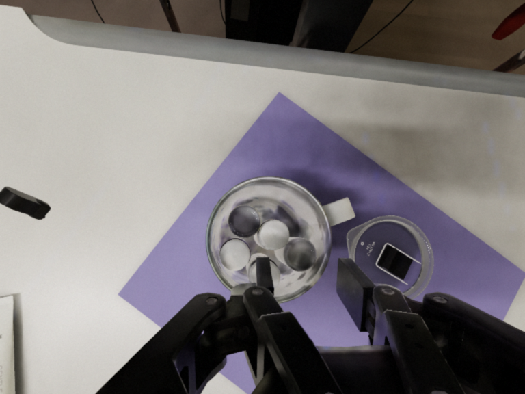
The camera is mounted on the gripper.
Prompt: Which way must you shift to be aligned with the surface at (150, 270): left or right?
Response: left

Prompt: What does the arm have to do, in the gripper's frame, to bring its fingertips to the surface at (159, 283)? Measure in centimetres. Digits only. Count right and up and forward as positive.
Response: (-11.7, -5.9, +10.6)

Prompt: how far do the fingers have to go forward to get to the surface at (245, 148)
Measure in centimetres. Digits only.
Response: 15.1

Prompt: In this picture, the surface at (245, 148) is left of the gripper or right?
Response: left

Prompt: what's the forward distance to the surface at (150, 270) from the fingertips along the gripper's pointing direction
Measure in centimetres. Digits only.
Response: 11.0

